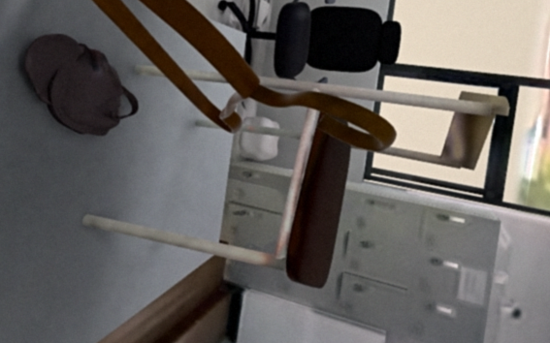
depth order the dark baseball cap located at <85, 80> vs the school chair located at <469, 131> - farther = school chair
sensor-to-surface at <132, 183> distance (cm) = 103.6
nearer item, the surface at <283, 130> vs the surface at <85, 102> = surface at <85, 102>
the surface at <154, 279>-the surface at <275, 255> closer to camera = surface at <275, 255>
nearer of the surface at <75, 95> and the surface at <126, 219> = surface at <75, 95>
